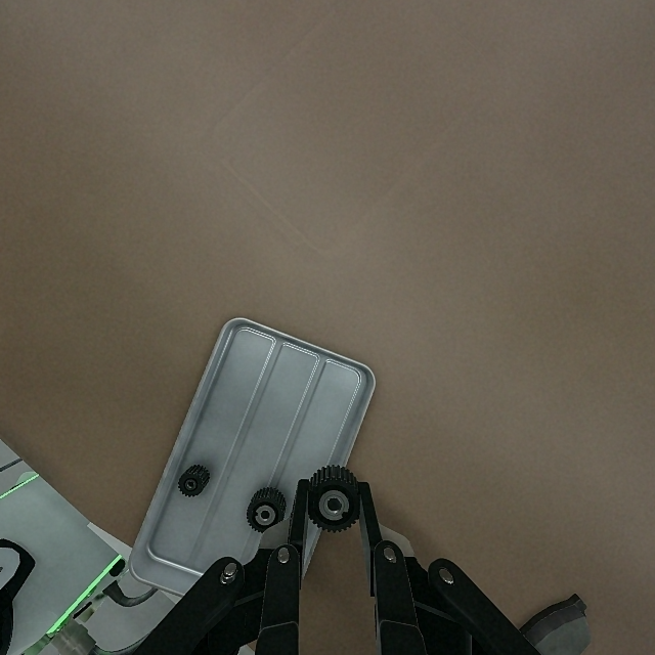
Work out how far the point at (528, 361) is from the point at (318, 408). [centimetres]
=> 20.6 centimeters.
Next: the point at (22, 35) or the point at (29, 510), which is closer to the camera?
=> The point at (22, 35).
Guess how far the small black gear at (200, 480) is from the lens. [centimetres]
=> 17.3 centimeters.
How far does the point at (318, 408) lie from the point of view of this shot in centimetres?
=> 18.5 centimeters.
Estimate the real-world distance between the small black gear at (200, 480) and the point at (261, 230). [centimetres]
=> 22.8 centimeters.
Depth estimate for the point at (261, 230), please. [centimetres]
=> 18.8 centimeters.
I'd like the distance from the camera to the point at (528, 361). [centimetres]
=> 19.3 centimeters.
